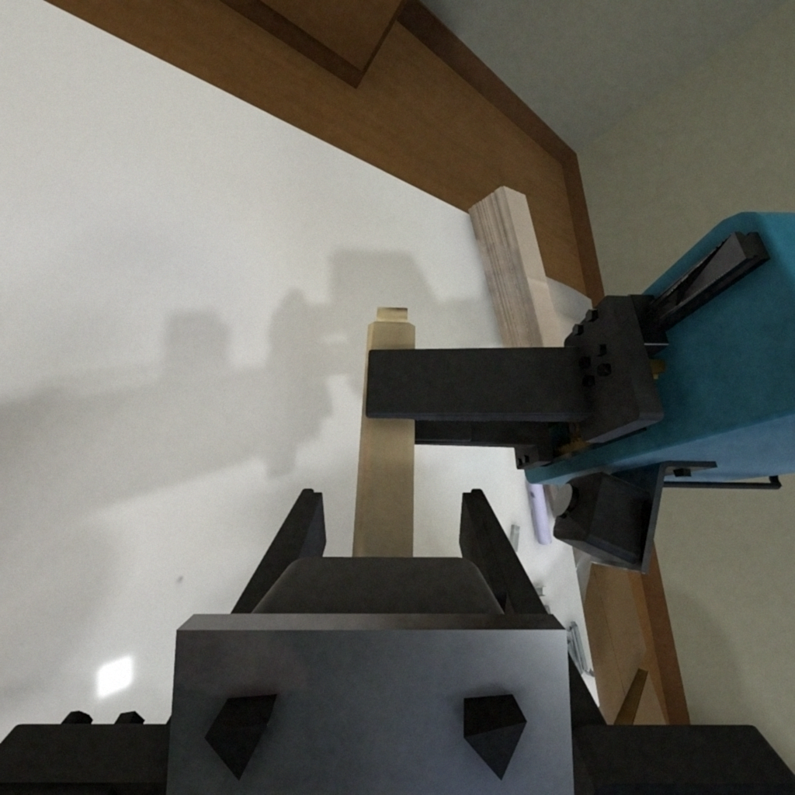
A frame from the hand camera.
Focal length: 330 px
[request] Shift the hand to face the spot at (565, 452): how much over and up or down (millimetres)? Format: JSON Positive means left and down.
[reply] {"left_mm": -68, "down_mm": -17}
[request] sideways and vertical correction to aim the gripper at the spot at (543, 305) (millimetres)? Format: JSON Use signs: + is left and down.
[reply] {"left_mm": -164, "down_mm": -59}
[request] What's the forward offset of the lavender marker from the fingertips along the tool axis (millimetres)? Format: JSON
[reply] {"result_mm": 207}
[request] How far is the spot at (565, 452) from where the picture was taken (millimetres)? Format: JSON
[reply] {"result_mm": 131}
[request] The gripper needs to line up with the lavender marker; what side-to-side move does that take (millimetres)? Format: JSON Count left as positive.
[reply] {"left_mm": -157}
[request] What is the distance that the fingertips are from the spot at (114, 481) (millimetres)? Format: JSON
[reply] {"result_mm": 146}
[request] Tell me the along-axis distance from the gripper's tips to the spot at (543, 305). In millimetres, please. Format: JSON
[reply] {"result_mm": 280}
